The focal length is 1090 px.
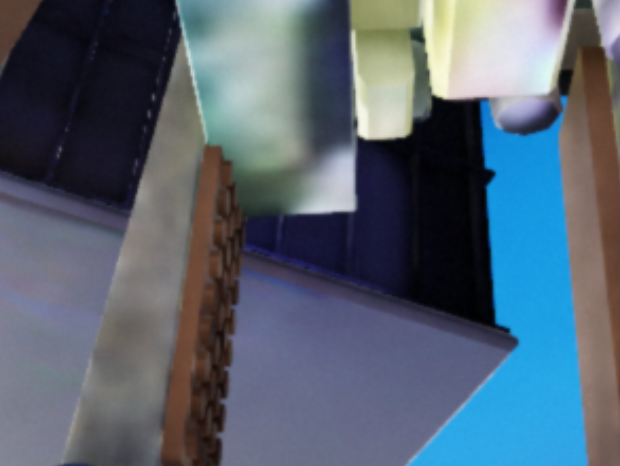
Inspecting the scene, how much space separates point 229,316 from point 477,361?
569 mm

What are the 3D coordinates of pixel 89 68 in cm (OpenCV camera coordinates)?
(-13.8, -10.4, 69.0)

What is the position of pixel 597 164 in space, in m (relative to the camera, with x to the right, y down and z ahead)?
(0.033, -0.008, 0.121)

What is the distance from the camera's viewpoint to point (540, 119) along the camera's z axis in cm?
13.4

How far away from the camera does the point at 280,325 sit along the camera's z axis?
666mm

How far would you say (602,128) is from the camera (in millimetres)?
124

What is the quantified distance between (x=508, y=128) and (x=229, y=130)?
3.6 cm

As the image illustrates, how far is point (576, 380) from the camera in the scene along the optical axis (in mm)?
1702

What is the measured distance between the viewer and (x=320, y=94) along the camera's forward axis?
0.386 ft

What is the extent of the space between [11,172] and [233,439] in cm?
26.4

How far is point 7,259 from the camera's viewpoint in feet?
2.08

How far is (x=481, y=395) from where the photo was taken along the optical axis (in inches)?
68.81

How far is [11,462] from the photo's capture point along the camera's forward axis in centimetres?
80.8

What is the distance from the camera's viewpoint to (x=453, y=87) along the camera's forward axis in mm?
124

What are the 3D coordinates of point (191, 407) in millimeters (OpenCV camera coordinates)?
(-12, 17, 111)
